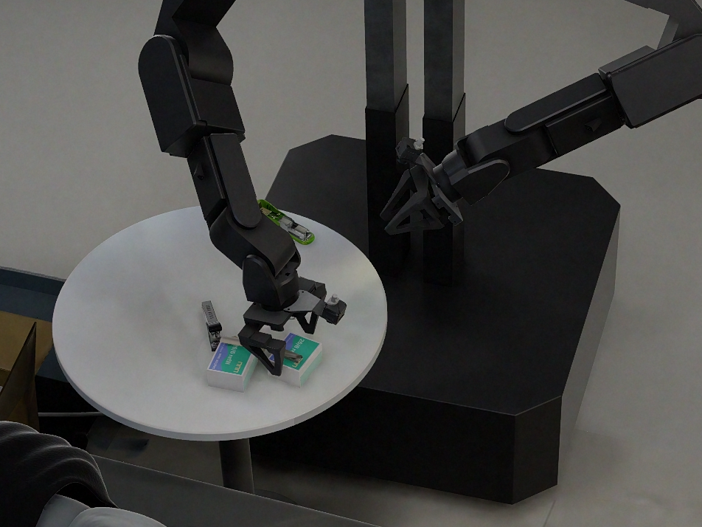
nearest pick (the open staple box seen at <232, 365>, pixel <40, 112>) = the open staple box seen at <232, 365>
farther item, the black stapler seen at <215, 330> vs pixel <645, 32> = pixel <645, 32>
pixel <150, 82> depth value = 3.15 meters
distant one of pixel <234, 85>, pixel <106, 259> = pixel <234, 85>
